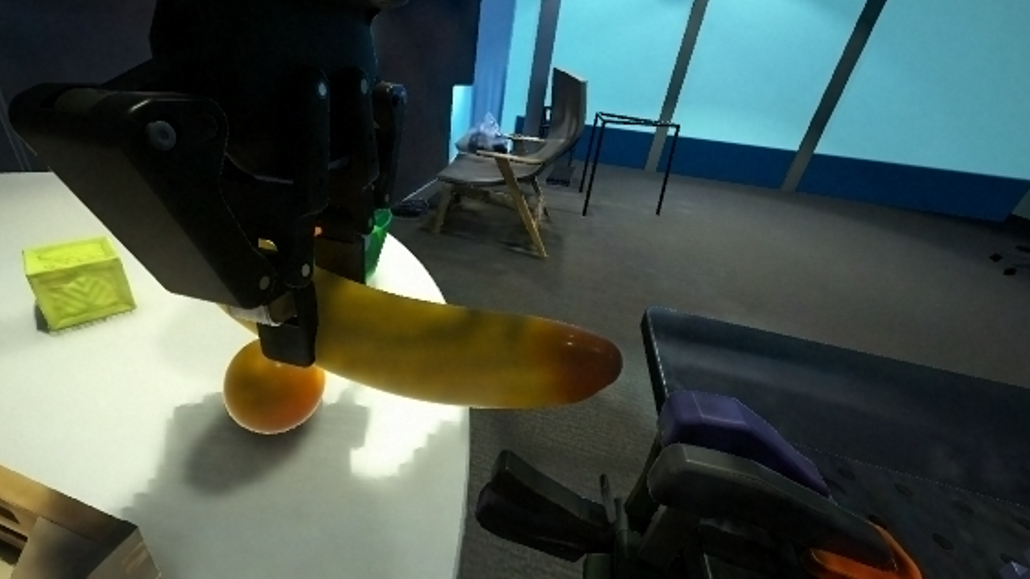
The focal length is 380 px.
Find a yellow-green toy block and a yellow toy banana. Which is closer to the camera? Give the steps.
Yellow-green toy block: at (74, 290), depth: about 30.7 cm
Yellow toy banana: at (536, 376), depth: about 11.8 cm
Compare the depths: 11.8 < 30.7
Closer to the camera: yellow toy banana
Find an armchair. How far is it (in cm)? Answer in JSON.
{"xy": [506, 167], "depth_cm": 203.4}
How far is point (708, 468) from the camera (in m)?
0.160
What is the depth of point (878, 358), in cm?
32.0
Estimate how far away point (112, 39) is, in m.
0.952
